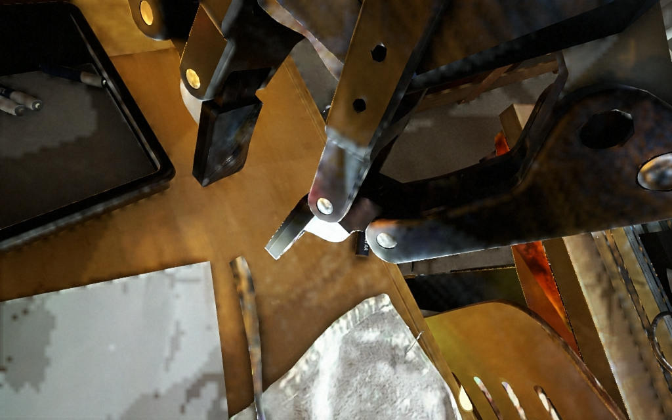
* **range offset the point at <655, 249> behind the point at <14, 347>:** 132 mm
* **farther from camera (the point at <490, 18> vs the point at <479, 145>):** the point at <479, 145>
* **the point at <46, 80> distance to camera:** 223 mm
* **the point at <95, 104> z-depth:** 232 mm
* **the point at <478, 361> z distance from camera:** 337 mm
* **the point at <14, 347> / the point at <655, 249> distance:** 647 mm
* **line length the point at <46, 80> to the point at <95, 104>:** 40 mm
